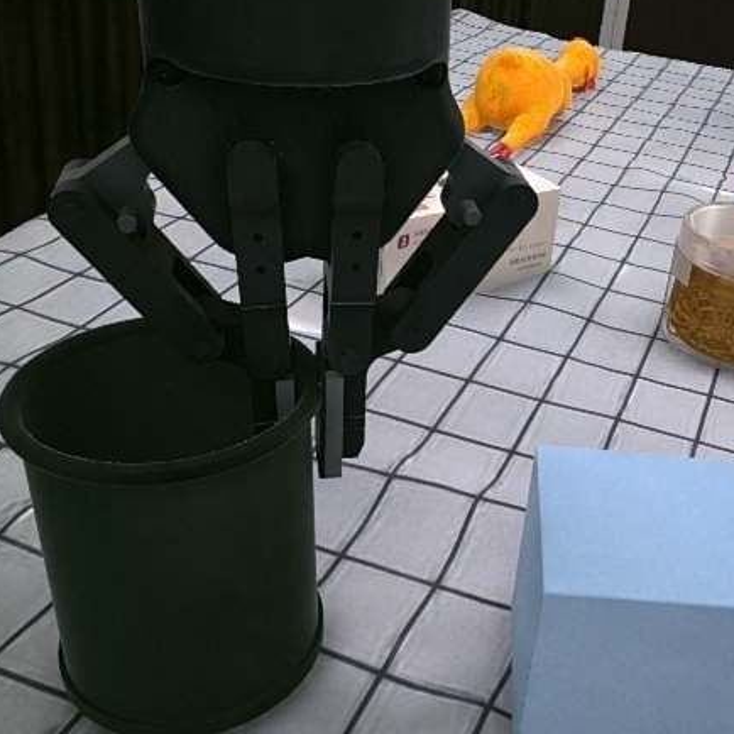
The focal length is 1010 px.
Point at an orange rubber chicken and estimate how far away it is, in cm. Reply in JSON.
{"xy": [518, 73], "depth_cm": 84.9}
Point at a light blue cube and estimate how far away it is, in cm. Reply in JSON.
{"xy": [643, 623], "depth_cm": 27.5}
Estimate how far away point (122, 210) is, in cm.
25.5
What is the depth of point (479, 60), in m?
1.096
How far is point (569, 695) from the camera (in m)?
0.288
